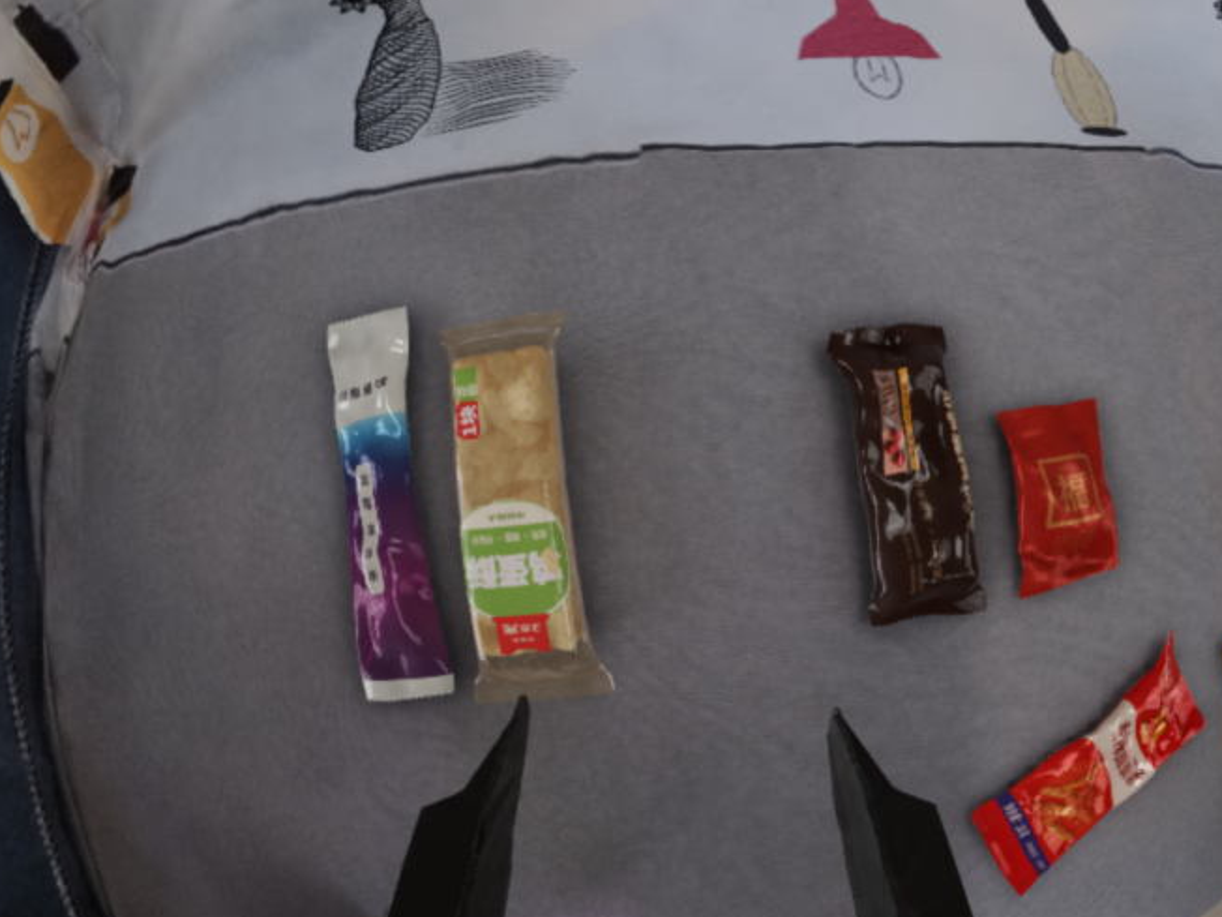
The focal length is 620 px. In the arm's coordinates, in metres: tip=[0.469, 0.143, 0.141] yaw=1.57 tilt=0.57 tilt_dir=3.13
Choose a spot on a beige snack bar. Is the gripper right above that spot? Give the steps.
Beige snack bar: pixel (501, 400)
Going straight down, the gripper lands at: (673, 641)
Error right in the picture ~ -0.062 m
Error up in the picture ~ 0.087 m
Picture right, in the arm's axes = (cos(yaw), sin(yaw)) = (cos(1.57), sin(1.57)) = (0.001, 1.000)
Picture up, in the arm's axes = (-sin(yaw), cos(yaw)) = (-1.000, 0.001)
Move = error right * picture right + error up * picture up = -0.062 * (0.001, 1.000) + 0.087 * (-1.000, 0.001) = (-0.087, -0.062) m
Target = tip + move = (0.469, 0.143) + (-0.087, -0.062) = (0.382, 0.081) m
Distance to move = sqrt((-0.087)**2 + (-0.062)**2) = 0.107 m
Lined up (within 0.02 m)? 0.107 >= 0.02, so no
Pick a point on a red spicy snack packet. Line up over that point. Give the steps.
Red spicy snack packet: pixel (1022, 846)
Going straight down, the gripper lands at: (673, 641)
Error right in the picture ~ 0.149 m
Error up in the picture ~ -0.107 m
Picture right, in the arm's axes = (cos(yaw), sin(yaw)) = (cos(1.57), sin(1.57)) = (0.001, 1.000)
Picture up, in the arm's axes = (-sin(yaw), cos(yaw)) = (-1.000, 0.001)
Move = error right * picture right + error up * picture up = 0.149 * (0.001, 1.000) + (-0.107) * (-1.000, 0.001) = (0.107, 0.149) m
Target = tip + move = (0.469, 0.143) + (0.107, 0.149) = (0.576, 0.292) m
Distance to move = sqrt(0.107**2 + 0.149**2) = 0.183 m
Already lined up (within 0.02 m)? 0.183 >= 0.02, so no
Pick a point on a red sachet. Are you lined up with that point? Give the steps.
Red sachet: pixel (1078, 486)
Going straight down, the gripper lands at: (673, 641)
Error right in the picture ~ 0.170 m
Error up in the picture ~ 0.052 m
Picture right, in the arm's axes = (cos(yaw), sin(yaw)) = (cos(1.57), sin(1.57)) = (0.001, 1.000)
Picture up, in the arm's axes = (-sin(yaw), cos(yaw)) = (-1.000, 0.001)
Move = error right * picture right + error up * picture up = 0.170 * (0.001, 1.000) + 0.052 * (-1.000, 0.001) = (-0.052, 0.170) m
Target = tip + move = (0.469, 0.143) + (-0.052, 0.170) = (0.417, 0.313) m
Distance to move = sqrt((-0.052)**2 + 0.170**2) = 0.178 m
Lined up (within 0.02 m)? 0.178 >= 0.02, so no
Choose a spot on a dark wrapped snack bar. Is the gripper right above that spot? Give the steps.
Dark wrapped snack bar: pixel (896, 370)
Going straight down, the gripper lands at: (673, 641)
Error right in the picture ~ 0.085 m
Error up in the picture ~ 0.100 m
Picture right, in the arm's axes = (cos(yaw), sin(yaw)) = (cos(1.57), sin(1.57)) = (0.001, 1.000)
Picture up, in the arm's axes = (-sin(yaw), cos(yaw)) = (-1.000, 0.001)
Move = error right * picture right + error up * picture up = 0.085 * (0.001, 1.000) + 0.100 * (-1.000, 0.001) = (-0.100, 0.085) m
Target = tip + move = (0.469, 0.143) + (-0.100, 0.085) = (0.369, 0.228) m
Distance to move = sqrt((-0.100)**2 + 0.085**2) = 0.131 m
Lined up (within 0.02 m)? 0.131 >= 0.02, so no
